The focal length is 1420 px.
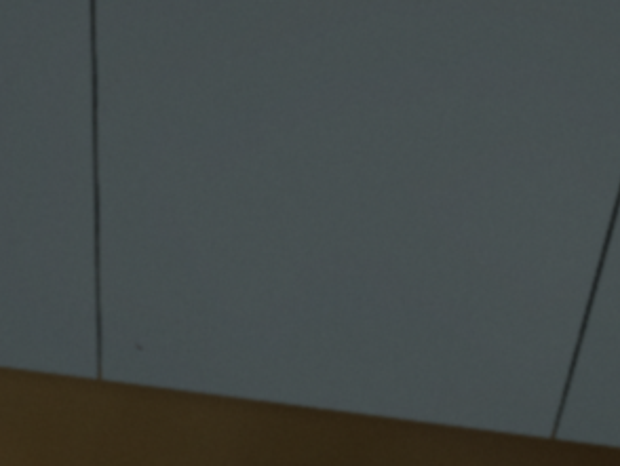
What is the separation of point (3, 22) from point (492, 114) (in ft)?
1.221

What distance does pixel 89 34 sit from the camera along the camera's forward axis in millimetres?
1063

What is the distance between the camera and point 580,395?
4.021 feet

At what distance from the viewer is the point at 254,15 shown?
3.414 feet

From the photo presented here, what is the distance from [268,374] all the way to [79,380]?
1.728 feet

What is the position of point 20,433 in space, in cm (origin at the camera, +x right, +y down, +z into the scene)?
(-36.9, 25.4, 177.7)

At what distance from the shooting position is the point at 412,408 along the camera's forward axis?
4.115 feet

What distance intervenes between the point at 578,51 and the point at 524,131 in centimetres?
7.6

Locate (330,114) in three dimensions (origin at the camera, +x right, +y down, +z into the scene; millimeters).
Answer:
(15, -89, 1084)

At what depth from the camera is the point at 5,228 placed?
118.0 cm

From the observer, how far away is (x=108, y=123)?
110.8cm

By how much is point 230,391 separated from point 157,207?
20.5cm

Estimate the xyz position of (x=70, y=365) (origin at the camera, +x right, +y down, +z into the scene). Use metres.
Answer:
(-0.216, 0.120, 1.265)

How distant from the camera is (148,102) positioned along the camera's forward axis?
109.3 centimetres

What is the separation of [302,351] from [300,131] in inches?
8.78

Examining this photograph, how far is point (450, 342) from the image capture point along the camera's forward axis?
3.954ft

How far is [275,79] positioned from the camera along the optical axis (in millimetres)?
1070
